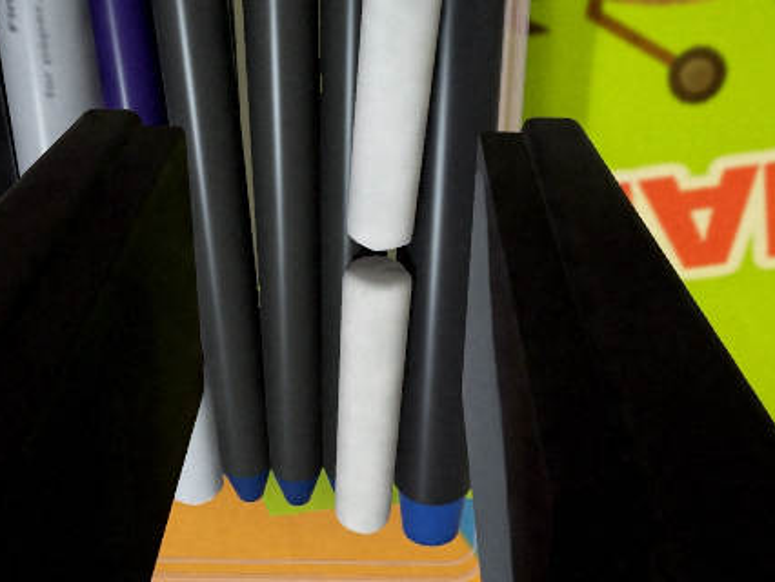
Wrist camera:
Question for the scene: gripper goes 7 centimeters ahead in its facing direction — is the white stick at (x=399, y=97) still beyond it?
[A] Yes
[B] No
B
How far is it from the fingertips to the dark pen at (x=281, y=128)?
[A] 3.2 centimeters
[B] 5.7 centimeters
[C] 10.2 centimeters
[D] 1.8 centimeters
B
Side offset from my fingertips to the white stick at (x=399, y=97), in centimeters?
right 0.5 centimeters
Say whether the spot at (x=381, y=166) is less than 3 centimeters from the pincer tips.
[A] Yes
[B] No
B
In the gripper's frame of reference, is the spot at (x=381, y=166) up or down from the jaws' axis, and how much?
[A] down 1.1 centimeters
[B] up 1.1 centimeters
A
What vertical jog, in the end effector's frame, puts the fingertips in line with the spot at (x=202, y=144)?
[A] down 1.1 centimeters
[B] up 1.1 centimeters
A
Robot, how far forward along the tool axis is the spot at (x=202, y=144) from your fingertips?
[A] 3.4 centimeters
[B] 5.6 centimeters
B
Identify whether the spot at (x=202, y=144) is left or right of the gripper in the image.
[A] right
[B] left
B
